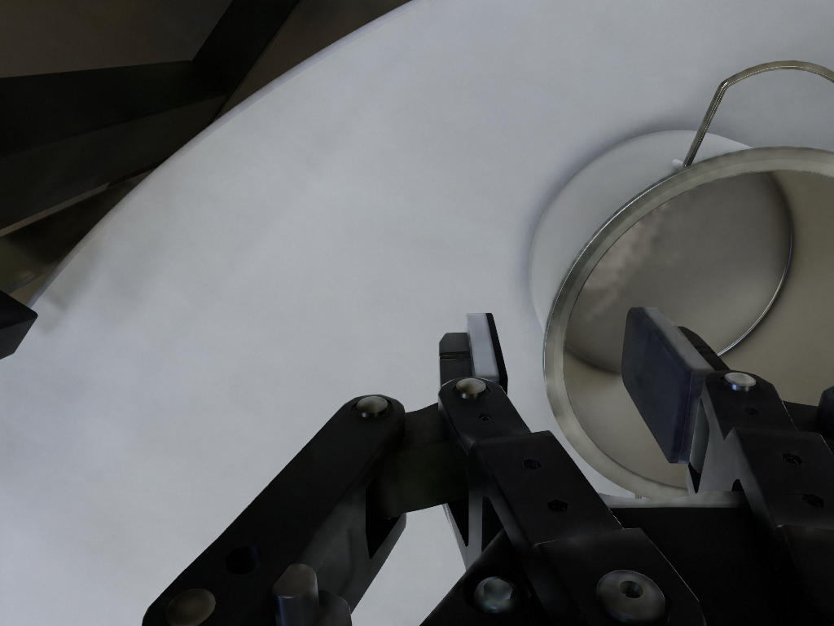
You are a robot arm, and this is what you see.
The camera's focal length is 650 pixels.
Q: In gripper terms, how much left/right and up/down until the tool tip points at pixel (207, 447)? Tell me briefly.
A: 12.0cm left and 7.9cm down to line up with pixel (207, 447).
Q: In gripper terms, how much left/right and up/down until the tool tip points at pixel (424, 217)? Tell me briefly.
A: 3.4cm left and 1.6cm up to line up with pixel (424, 217).
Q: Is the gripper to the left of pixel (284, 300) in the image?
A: no
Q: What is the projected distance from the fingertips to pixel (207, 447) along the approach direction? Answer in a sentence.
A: That'd be 6.6cm.
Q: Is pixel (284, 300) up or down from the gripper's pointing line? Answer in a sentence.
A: In the gripper's frame, pointing straight at pixel (284, 300) requires the gripper to move down.
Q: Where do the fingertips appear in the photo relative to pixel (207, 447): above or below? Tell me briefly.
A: In the photo, the fingertips are above pixel (207, 447).
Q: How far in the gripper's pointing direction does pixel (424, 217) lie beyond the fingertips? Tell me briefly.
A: Approximately 6.5cm.
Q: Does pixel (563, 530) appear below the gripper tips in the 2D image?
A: Yes.
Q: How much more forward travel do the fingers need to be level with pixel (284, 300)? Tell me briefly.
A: 6.5cm ahead.
